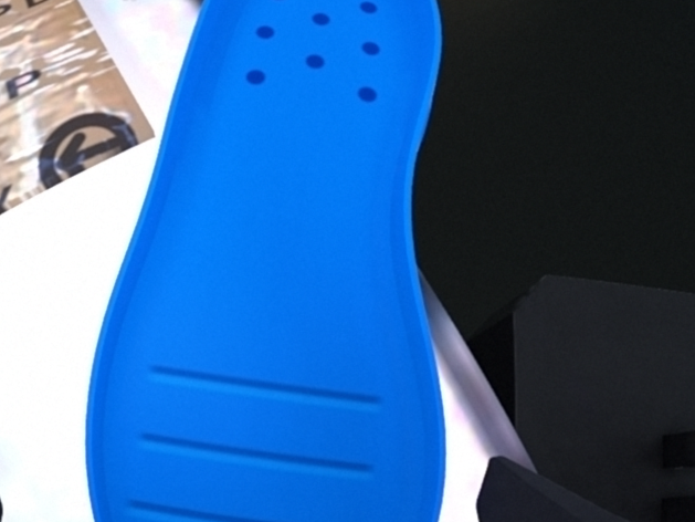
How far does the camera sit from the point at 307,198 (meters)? 0.152 metres.
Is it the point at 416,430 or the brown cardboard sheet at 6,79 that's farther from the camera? The brown cardboard sheet at 6,79.
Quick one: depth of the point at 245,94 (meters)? 0.158 metres.
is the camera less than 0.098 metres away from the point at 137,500 No.
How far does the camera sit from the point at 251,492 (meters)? 0.130 metres.
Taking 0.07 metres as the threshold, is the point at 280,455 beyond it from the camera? Yes.
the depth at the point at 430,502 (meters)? 0.129 metres.
